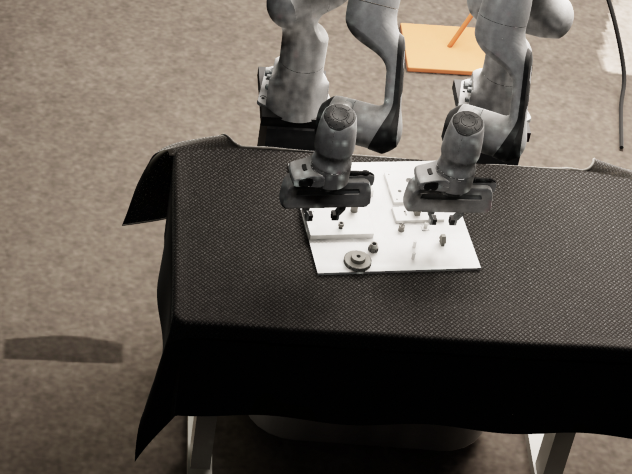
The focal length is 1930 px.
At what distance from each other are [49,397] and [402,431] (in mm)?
922

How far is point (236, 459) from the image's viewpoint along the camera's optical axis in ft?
16.238

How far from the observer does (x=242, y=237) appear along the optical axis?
4.395 metres

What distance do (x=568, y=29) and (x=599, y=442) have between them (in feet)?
3.954

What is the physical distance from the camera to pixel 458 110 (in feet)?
14.157

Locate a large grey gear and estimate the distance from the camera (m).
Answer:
[359, 262], 4.347 m

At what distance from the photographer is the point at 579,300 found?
438.0 cm

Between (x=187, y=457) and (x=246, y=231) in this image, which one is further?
(x=187, y=457)

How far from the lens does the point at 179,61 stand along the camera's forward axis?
618.1cm

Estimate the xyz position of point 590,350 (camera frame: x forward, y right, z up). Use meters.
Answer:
(4.274, 0.607, -0.252)

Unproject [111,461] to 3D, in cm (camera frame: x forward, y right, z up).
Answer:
(488.9, -51.8, -56.9)

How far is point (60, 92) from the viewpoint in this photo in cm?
598.6

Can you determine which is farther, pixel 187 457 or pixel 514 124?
pixel 187 457

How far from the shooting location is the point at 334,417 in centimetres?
435.9

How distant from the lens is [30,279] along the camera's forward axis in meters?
5.347

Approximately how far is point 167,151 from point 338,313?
29.88 inches

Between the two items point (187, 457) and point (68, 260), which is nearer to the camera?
point (187, 457)

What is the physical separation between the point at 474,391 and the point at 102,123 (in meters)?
1.982
